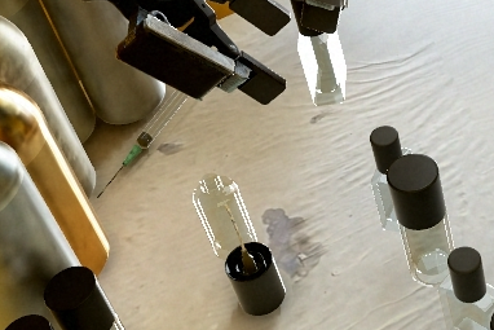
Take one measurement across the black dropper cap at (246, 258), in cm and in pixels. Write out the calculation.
True span ≈ 3.2 cm
Endpoints: (225, 267), (270, 249)
Span in the image = √((270 - 225)² + (267 - 249)²) = 48 px
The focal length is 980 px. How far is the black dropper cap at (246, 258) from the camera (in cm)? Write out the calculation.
Depth = focal length · true span / span in the image = 980 · 3.2 / 48 = 65.3 cm
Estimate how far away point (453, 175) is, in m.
0.705
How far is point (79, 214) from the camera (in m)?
0.674
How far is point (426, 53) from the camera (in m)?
0.815
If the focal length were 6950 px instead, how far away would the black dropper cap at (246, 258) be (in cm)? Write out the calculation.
Depth = focal length · true span / span in the image = 6950 · 3.2 / 48 = 463.3 cm
